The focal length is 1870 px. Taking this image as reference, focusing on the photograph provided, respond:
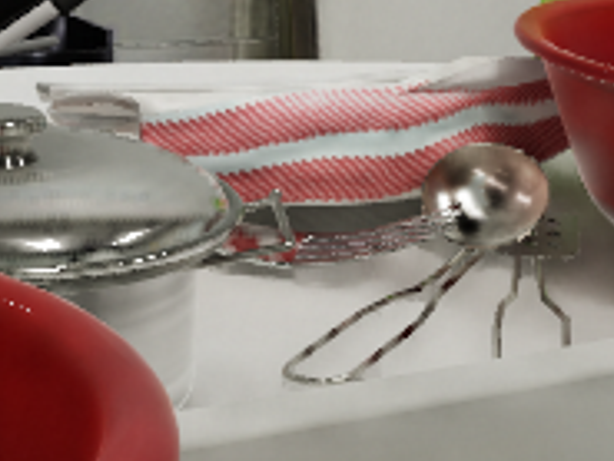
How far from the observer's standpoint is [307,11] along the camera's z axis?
1374 millimetres

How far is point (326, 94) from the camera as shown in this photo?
484 mm

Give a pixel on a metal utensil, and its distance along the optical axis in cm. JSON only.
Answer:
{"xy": [519, 197], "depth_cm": 49.0}

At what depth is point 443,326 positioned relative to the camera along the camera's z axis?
430mm

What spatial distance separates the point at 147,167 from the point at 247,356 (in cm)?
6.3

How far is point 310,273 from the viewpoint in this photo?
46.3 cm

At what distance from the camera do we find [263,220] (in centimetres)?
50.5

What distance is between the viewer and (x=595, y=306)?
0.450 metres

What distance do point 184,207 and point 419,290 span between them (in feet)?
0.379

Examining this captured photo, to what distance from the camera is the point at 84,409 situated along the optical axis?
151mm

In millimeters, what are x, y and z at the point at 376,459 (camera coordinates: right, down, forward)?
(11, 37, 301)

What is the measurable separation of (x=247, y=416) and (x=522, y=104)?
24.6 cm

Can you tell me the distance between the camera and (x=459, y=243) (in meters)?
0.477

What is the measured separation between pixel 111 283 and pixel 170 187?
0.099 feet

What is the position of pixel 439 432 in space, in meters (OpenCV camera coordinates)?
(0.022, 0.033, 0.307)
